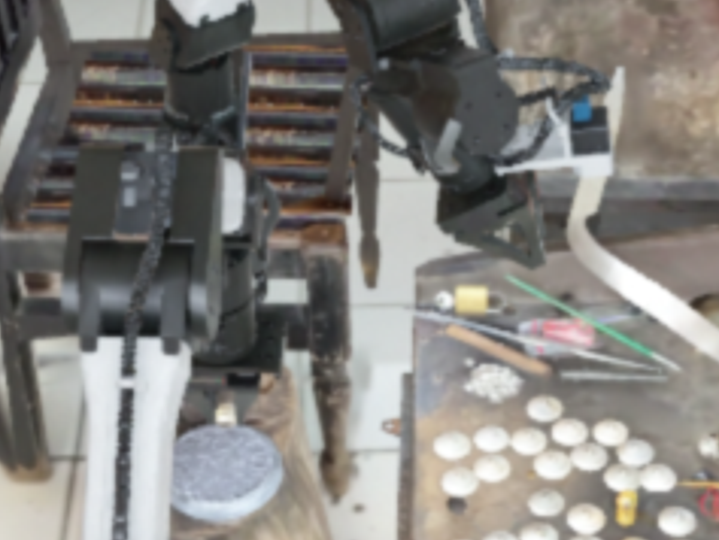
the long silver strip at (684,320) camera depth	1.55 metres
camera depth of the spot at pixel (53,171)	2.44 metres
the spot at pixel (280,53) vs the spot at pixel (210,377) farther	The spot at pixel (280,53)
